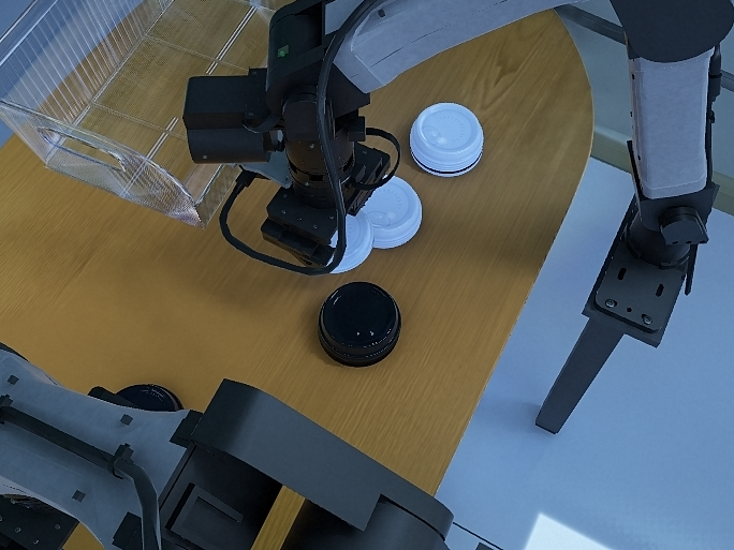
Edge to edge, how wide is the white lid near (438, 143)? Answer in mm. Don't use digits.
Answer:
Eighty-one millimetres
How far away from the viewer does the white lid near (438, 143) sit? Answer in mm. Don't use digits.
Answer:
Eight hundred eighty-one millimetres
